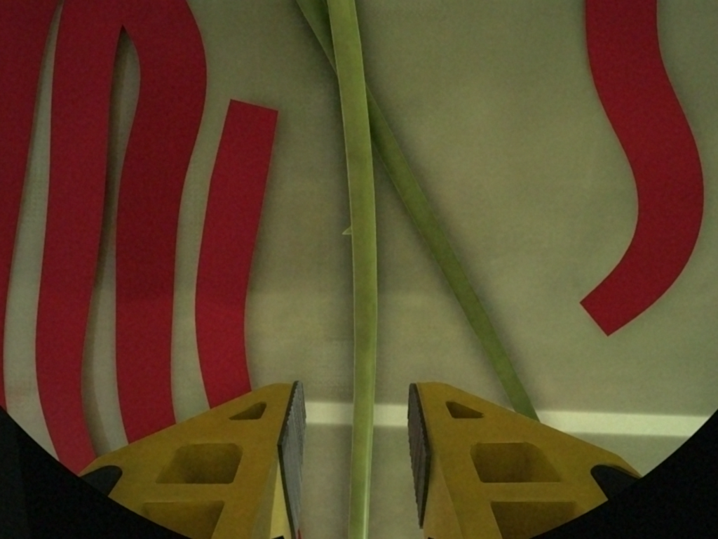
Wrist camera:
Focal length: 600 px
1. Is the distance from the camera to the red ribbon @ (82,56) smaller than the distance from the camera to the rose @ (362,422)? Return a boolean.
true
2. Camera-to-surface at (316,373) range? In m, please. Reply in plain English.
Relative to the camera, the surface at (316,373) sits at a depth of 0.139 m.
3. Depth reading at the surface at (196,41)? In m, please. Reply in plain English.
From the lens, the surface at (196,41) is about 0.111 m away.
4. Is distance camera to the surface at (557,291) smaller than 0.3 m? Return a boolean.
true
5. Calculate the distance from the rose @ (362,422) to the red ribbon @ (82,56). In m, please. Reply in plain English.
The vector from the rose @ (362,422) to the red ribbon @ (82,56) has a length of 0.092 m.
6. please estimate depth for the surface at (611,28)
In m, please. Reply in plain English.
The surface at (611,28) sits 0.108 m from the camera.
